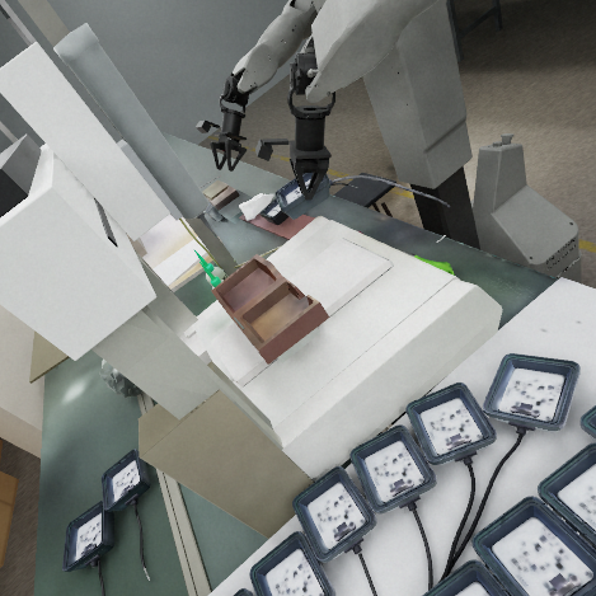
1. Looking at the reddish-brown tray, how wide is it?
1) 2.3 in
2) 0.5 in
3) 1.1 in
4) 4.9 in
4) 4.9 in
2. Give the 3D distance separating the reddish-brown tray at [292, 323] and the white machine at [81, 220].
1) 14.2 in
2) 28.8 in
1) 14.2 in
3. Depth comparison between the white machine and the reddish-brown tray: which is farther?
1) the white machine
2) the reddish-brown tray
2) the reddish-brown tray
